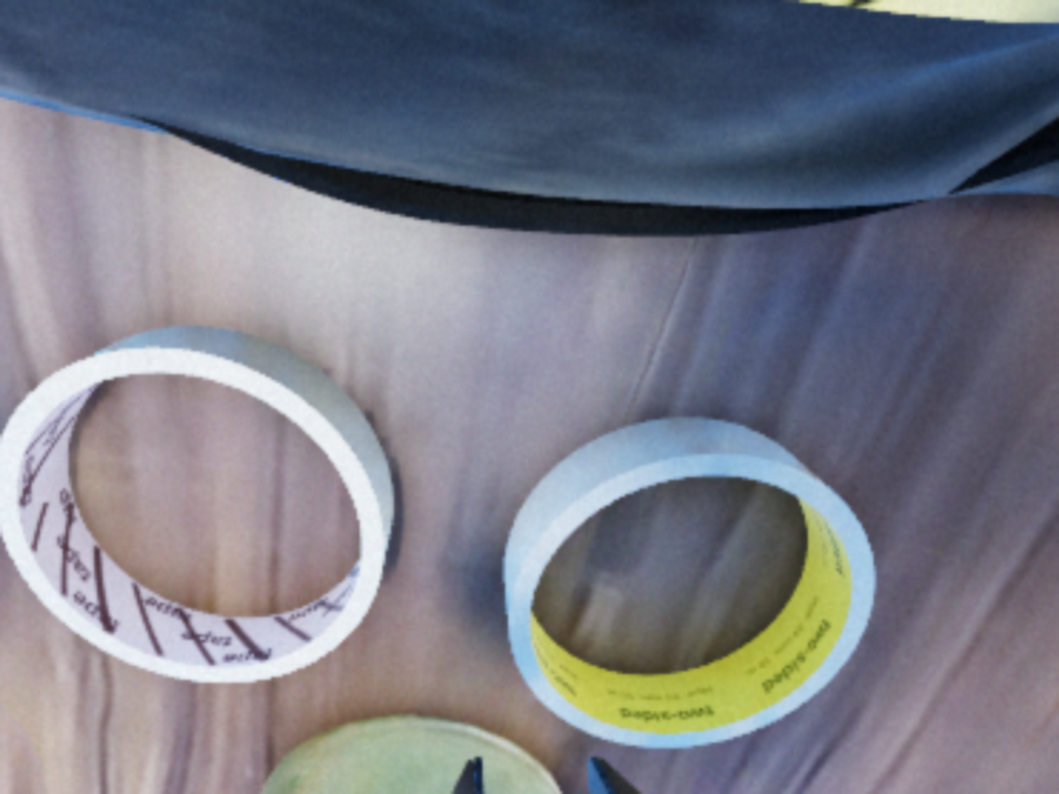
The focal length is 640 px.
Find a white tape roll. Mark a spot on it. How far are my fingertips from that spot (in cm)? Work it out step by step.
Where the fingertips would meet: at (536, 768), depth ≈ 14.9 cm
White tape roll: at (794, 675), depth ≈ 18.3 cm
Ahead = object depth − fingertip depth = 18.3 − 14.9 = 3.4 cm
Right of the fingertips ≈ 7.7 cm
Down from the fingertips ≈ -1.1 cm
Distance = √(ahead² + right² + down²) = √(3.4² + 7.7² + (-1.1)²) = 8.5 cm
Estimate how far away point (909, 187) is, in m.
0.100
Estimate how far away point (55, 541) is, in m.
0.174
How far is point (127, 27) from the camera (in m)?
0.068
